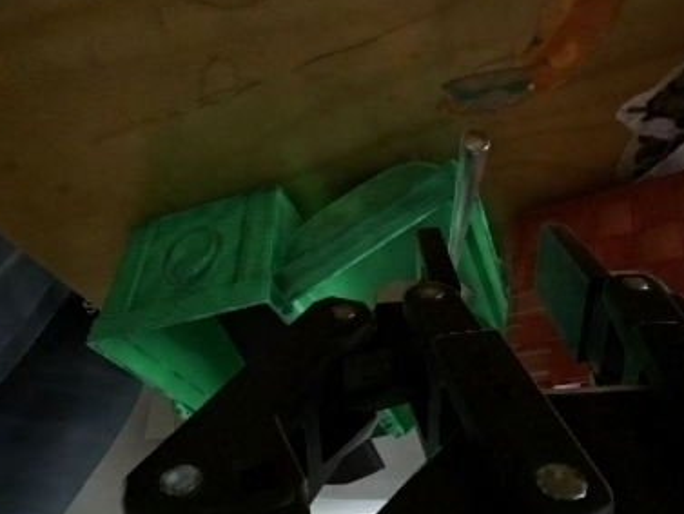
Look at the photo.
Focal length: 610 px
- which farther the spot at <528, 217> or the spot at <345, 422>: spot at <528, 217>
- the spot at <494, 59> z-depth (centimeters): 20.0
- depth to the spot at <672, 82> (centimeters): 20.7
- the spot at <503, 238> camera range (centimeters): 27.7
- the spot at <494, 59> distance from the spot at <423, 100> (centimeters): 2.8
